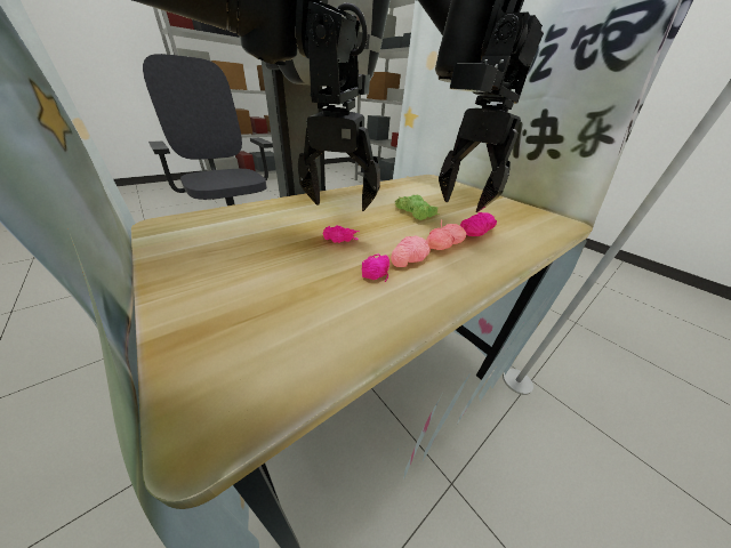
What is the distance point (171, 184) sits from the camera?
60.74 inches

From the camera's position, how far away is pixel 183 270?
0.42 metres

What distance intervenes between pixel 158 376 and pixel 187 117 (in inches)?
77.44

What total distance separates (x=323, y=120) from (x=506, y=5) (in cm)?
31.9

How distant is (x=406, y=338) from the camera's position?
0.33 m

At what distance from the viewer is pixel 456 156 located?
484 mm

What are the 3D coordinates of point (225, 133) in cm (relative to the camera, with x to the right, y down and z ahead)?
(-97.9, -98.6, 175.9)

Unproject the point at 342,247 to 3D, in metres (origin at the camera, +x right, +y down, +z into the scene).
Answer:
(-0.048, -0.055, 0.518)

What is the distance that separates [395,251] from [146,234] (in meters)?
0.50

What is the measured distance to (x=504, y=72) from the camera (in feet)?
1.19

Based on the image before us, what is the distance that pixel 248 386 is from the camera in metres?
0.27

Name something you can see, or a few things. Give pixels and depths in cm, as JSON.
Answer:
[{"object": "loose tangled pink yarn", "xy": [336, 236], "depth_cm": 52.0}, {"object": "small pink yarn skein", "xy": [379, 267], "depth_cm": 41.3}, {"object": "salmon pink yarn skein", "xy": [411, 251], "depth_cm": 44.5}]

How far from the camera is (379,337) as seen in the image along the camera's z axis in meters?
0.33

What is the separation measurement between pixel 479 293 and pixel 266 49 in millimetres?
467

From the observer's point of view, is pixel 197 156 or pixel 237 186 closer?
pixel 237 186

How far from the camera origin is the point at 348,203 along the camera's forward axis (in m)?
0.72

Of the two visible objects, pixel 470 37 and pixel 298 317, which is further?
pixel 470 37

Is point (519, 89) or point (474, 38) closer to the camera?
point (474, 38)
